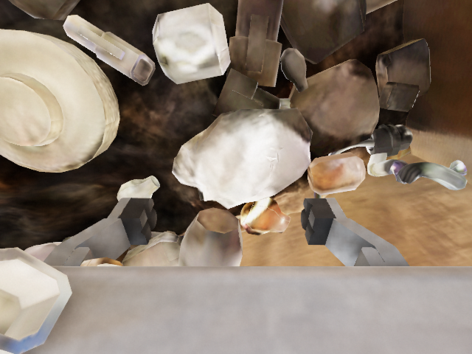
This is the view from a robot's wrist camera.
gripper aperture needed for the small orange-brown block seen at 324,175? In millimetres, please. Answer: 34mm
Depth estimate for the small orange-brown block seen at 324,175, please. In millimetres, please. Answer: 190mm
